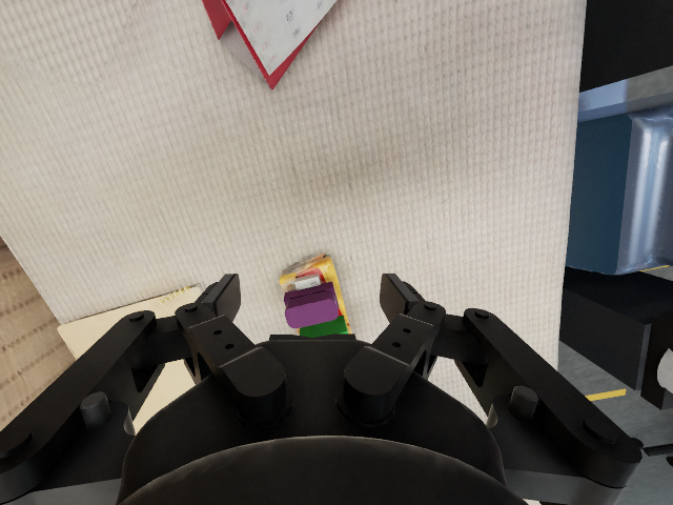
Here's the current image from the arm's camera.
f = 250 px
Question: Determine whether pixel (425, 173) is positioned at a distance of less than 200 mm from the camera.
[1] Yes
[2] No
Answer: 2

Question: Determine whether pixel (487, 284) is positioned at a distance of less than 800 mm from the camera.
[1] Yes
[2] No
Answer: 1

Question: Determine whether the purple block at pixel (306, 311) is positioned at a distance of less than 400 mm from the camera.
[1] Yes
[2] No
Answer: 1

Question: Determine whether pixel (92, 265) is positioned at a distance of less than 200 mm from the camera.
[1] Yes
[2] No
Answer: 2

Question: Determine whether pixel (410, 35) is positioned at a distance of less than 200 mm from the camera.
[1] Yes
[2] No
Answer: 2

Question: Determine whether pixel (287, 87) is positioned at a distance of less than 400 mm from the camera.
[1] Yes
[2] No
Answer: 1

